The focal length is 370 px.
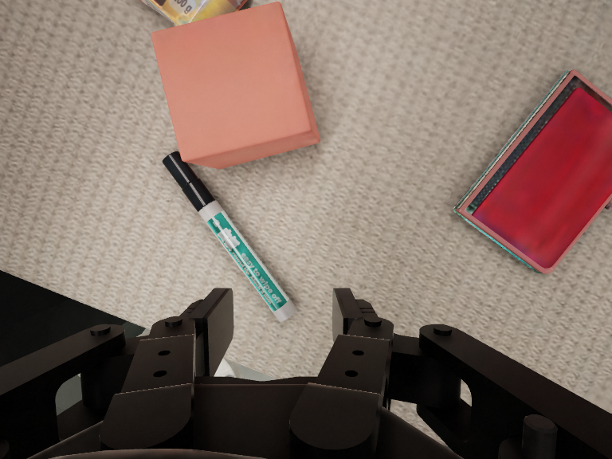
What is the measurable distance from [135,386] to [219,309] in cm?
6.5

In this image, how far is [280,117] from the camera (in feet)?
0.67

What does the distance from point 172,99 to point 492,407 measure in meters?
0.20

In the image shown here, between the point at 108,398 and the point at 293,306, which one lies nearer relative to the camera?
the point at 108,398

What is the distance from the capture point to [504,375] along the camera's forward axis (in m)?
0.08

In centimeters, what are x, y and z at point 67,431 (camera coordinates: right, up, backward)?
(-5.9, -5.0, -9.1)

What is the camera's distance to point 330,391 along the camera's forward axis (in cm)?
6.0

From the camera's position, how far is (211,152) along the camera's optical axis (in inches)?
8.14

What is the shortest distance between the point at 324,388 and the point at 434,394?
0.05 m

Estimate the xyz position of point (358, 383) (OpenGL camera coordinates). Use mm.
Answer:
(10, -28, -67)

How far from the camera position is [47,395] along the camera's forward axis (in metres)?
0.08

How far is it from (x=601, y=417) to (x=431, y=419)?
0.137ft

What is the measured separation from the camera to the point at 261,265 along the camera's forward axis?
27.4 cm

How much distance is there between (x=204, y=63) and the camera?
202 millimetres

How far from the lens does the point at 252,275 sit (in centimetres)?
27.0

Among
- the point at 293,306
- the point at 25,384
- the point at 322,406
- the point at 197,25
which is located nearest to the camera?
the point at 322,406

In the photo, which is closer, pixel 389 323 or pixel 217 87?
pixel 389 323
